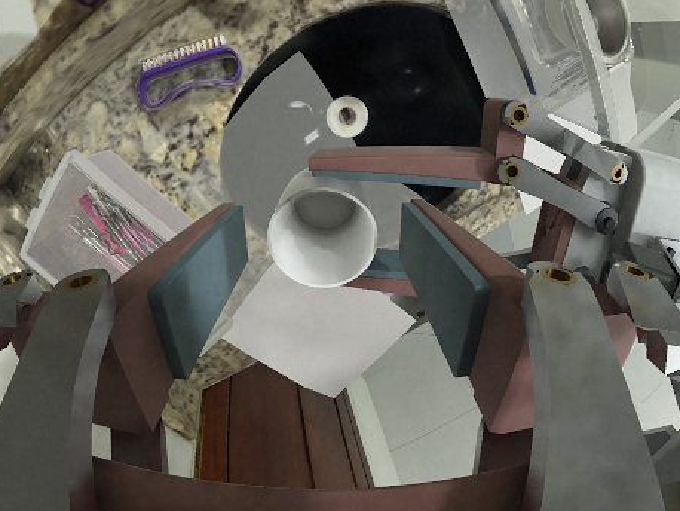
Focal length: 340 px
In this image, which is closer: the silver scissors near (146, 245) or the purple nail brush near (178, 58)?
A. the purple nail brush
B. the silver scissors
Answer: A
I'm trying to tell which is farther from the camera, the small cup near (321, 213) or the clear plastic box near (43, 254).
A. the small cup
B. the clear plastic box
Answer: B
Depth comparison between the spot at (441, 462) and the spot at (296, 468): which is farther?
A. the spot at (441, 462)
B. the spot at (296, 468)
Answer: A
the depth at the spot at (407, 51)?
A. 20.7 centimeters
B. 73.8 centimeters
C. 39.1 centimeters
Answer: C
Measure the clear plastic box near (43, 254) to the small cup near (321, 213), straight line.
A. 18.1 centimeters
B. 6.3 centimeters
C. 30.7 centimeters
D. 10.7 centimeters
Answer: C
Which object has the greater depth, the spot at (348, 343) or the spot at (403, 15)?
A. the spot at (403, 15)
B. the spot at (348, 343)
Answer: B
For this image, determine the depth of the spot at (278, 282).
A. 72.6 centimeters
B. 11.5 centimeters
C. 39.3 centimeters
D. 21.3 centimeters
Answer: C
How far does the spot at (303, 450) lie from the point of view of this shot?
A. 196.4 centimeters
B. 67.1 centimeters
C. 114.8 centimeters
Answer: B
